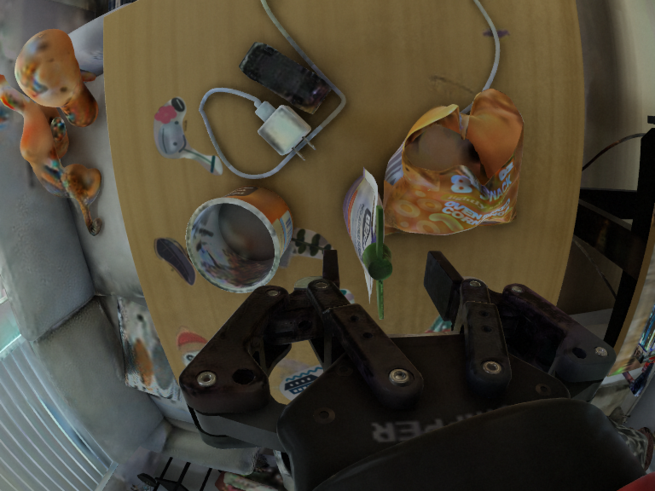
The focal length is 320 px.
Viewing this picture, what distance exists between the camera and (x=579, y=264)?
1.251 meters

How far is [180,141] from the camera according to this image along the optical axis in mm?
280

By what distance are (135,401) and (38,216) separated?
0.965 m

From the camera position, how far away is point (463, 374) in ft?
0.258

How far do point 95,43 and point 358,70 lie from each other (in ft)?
2.978

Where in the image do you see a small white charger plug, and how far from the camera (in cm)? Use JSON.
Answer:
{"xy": [286, 122], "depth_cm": 24.1}

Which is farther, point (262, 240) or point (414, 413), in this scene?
point (262, 240)

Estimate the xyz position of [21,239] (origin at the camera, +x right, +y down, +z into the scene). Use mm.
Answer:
(-1073, -19, 758)

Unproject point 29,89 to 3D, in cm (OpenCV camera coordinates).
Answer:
(-75.9, -39.9, 48.9)

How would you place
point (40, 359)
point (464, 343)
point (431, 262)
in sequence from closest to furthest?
point (464, 343), point (431, 262), point (40, 359)

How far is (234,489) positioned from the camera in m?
1.279

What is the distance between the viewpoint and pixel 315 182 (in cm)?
28.2

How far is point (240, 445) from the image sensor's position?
78 mm

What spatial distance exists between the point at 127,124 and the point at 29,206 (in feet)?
3.239

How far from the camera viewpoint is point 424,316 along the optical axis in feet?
1.046

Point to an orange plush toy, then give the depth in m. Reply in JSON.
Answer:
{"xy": [41, 57], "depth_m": 0.454}

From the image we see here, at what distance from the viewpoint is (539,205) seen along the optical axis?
0.261m

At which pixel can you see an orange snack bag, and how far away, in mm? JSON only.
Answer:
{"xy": [447, 181], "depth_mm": 197}

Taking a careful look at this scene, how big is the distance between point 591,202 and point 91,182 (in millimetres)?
1733

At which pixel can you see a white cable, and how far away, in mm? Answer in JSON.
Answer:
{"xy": [263, 111], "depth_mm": 247}

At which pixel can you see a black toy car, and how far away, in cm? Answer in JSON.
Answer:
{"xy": [268, 72], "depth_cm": 22.9}

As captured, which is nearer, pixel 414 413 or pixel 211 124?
pixel 414 413
